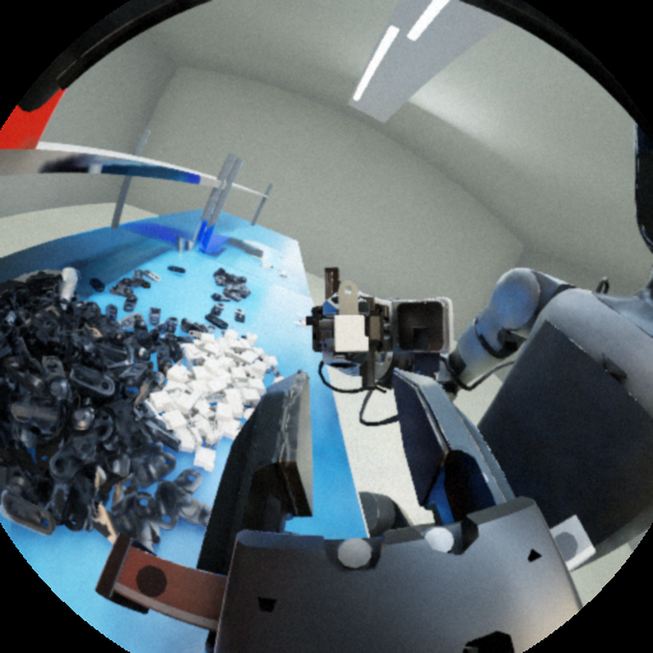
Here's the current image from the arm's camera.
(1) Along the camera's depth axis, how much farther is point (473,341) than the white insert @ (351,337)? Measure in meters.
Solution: Roughly 0.164 m farther from the camera.
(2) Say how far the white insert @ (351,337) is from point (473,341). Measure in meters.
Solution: Around 0.236 m.
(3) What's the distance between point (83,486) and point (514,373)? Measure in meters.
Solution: About 0.348 m.
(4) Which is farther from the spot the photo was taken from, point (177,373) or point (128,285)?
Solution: The farther one is point (128,285).
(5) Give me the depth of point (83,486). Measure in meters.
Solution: Close to 0.101 m.
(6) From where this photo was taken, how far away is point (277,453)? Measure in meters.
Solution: About 0.051 m.
